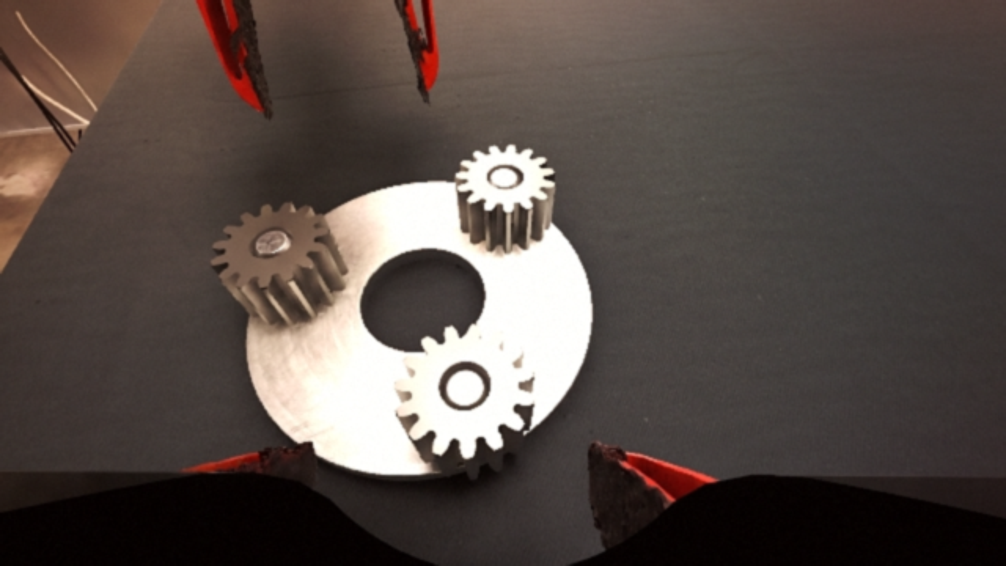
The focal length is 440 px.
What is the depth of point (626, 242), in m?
0.21
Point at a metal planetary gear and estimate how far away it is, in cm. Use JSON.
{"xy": [473, 430], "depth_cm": 12.3}
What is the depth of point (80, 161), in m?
0.24
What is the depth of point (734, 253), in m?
0.20
